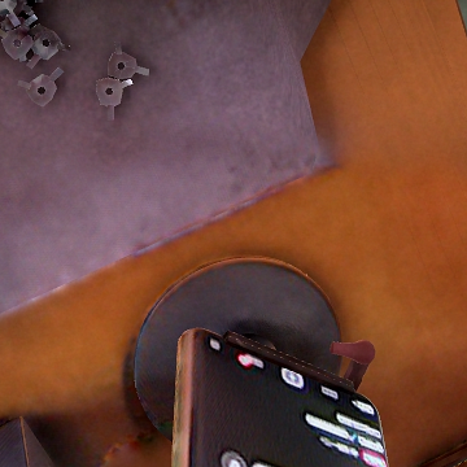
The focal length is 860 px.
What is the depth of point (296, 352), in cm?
32.4
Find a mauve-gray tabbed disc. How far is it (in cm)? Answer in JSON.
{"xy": [9, 39], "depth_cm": 27.2}
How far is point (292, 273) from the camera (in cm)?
31.7
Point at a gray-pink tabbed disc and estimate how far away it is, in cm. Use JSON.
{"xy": [38, 47], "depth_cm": 27.7}
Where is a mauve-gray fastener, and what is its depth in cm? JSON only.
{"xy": [47, 96], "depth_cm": 28.2}
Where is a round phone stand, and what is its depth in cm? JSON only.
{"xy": [265, 327], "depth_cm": 31.8}
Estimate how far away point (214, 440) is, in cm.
23.6
